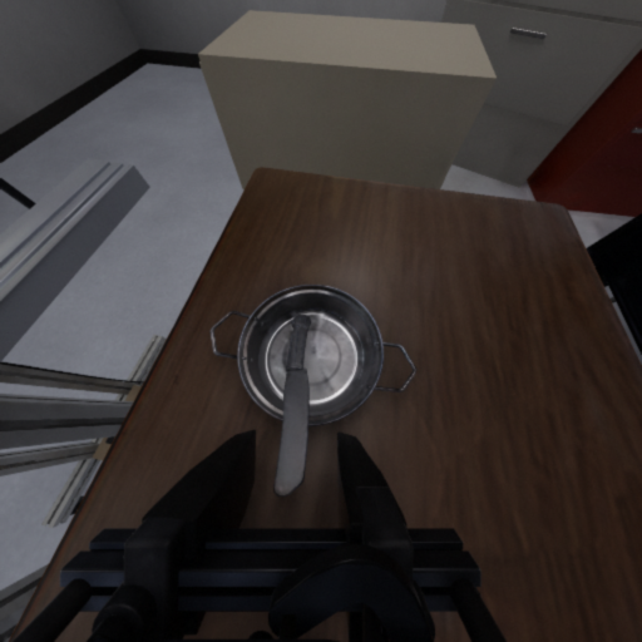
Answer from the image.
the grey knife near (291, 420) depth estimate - 0.117 m.
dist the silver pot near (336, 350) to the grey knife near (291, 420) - 0.067 m.
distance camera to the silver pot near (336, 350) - 0.167 m.
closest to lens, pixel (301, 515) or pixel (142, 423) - Pixel (301, 515).
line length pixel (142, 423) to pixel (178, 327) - 0.075 m.
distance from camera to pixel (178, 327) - 0.177 m.
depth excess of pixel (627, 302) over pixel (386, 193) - 0.057 m.
